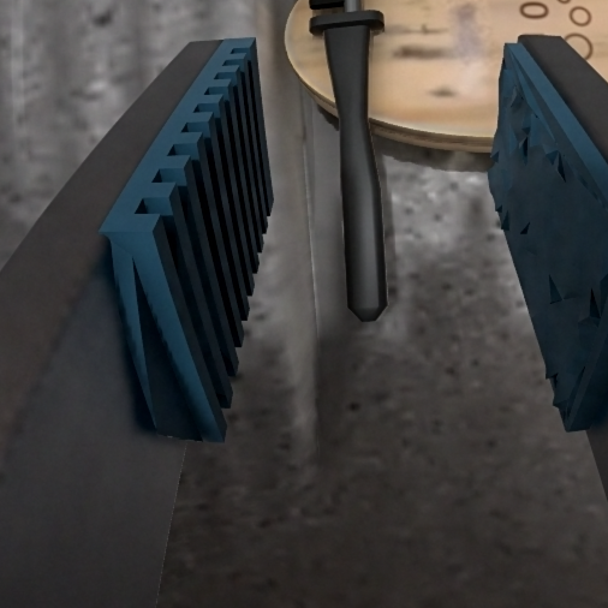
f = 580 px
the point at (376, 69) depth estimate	15.5 cm
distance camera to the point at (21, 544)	2.6 cm
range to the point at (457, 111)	15.0 cm
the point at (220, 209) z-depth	5.5 cm
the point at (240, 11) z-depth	13.6 cm
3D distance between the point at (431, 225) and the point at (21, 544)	18.6 cm
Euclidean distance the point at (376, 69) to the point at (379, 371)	9.4 cm
